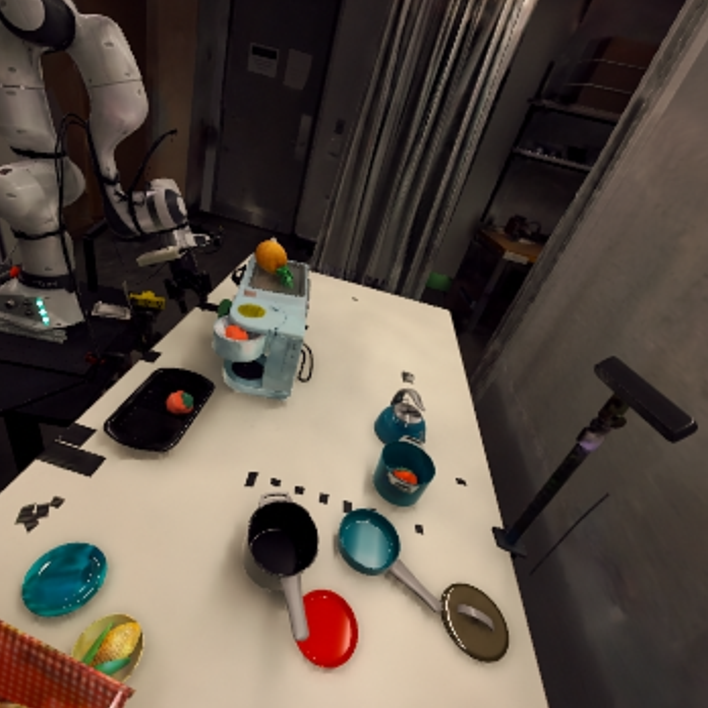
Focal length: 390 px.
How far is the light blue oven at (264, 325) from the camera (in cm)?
89.6
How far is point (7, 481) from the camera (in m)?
1.447
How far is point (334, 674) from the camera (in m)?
0.544
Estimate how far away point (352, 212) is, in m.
2.649
